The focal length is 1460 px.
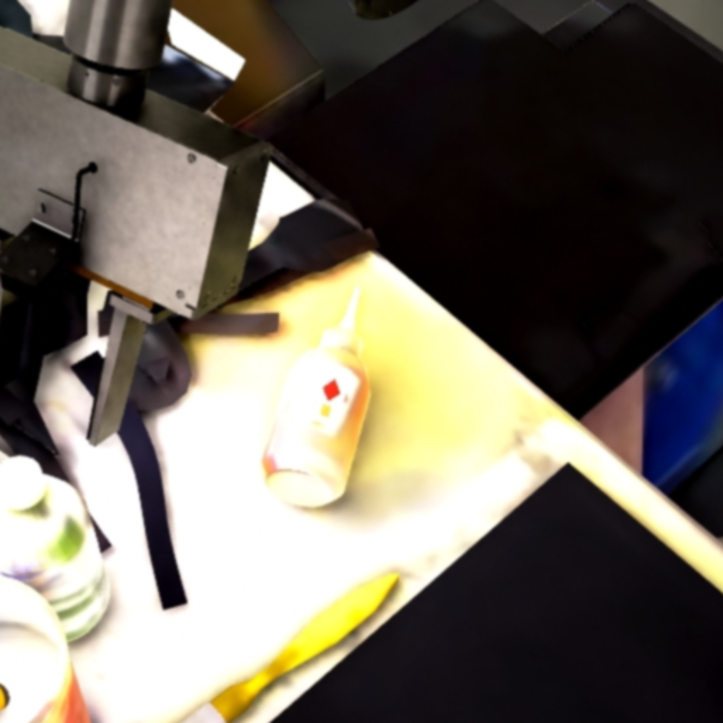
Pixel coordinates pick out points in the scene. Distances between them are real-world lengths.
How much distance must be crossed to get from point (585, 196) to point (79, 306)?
2.156ft

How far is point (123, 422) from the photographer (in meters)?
1.061

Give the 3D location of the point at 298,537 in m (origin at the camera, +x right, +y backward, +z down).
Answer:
(-0.045, -1.026, 0.124)

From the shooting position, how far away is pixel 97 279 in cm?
72.6

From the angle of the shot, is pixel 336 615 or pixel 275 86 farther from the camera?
pixel 275 86

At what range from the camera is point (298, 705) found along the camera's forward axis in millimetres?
951

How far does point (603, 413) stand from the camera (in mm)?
1511

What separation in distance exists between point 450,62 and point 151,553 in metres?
0.875

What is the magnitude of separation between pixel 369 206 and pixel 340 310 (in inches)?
17.65

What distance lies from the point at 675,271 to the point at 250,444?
0.633 m

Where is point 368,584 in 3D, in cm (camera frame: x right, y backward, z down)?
(0.5, -99.7, 15.3)

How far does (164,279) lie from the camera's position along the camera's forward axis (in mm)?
703

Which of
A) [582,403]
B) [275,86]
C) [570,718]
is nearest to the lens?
[570,718]

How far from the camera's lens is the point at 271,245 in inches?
45.88

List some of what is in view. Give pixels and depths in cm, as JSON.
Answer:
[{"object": "yellow brush", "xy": [313, 636], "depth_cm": 97.0}, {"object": "glue bottle", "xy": [327, 403], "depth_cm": 101.7}]

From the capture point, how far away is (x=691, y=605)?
0.997 metres

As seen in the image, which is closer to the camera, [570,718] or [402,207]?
[570,718]

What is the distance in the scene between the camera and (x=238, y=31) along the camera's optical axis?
1.765 m
